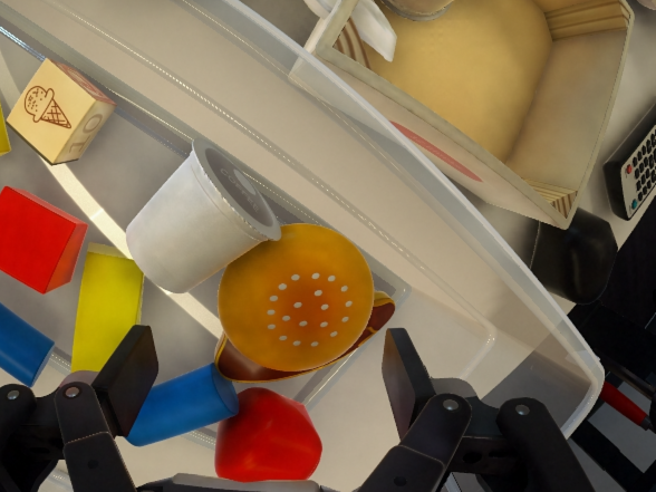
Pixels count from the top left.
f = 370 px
How much must you move, and which ways, to put your fingers on the spot at pixel (204, 369)?
Options: right 3.4 centimeters, down 3.4 centimeters, forward 2.0 centimeters | left 3.4 centimeters, up 3.4 centimeters, forward 2.0 centimeters | right 3.4 centimeters, up 3.4 centimeters, forward 2.0 centimeters | left 3.4 centimeters, down 3.4 centimeters, forward 2.0 centimeters
Answer: left 3.4 centimeters, down 3.4 centimeters, forward 2.0 centimeters
How far is the blue cylinder @ (196, 387) from where the fingertips are?
Options: 5.4 centimeters | 3.0 centimeters
Answer: 5.4 centimeters
How much up or down, in gripper terms, separates the jaws' aim from the orange toy bun @ (268, 304)? (in centimeters)
Answer: up 0.8 centimeters
You're looking through the wrist camera. How would you move to aim straight at the spot at pixel (331, 257)?
Options: left 2.4 centimeters, down 2.4 centimeters | right 2.4 centimeters, down 2.4 centimeters | left 2.4 centimeters, up 2.4 centimeters | right 2.4 centimeters, up 2.4 centimeters
Answer: right 2.4 centimeters, up 2.4 centimeters
sideways offset the spot at pixel (68, 244) vs gripper
Options: right 8.4 centimeters | left 8.4 centimeters
Answer: left 8.4 centimeters
what's the forward distance to the spot at pixel (68, 244) from the fingertips along the approach axis
(in centimeters)
Answer: 0.6 centimeters
Relative to the claw's center line in the wrist camera, how far up or down is the spot at pixel (68, 244)?
Options: up 3.4 centimeters | down 3.4 centimeters
Answer: up 3.4 centimeters
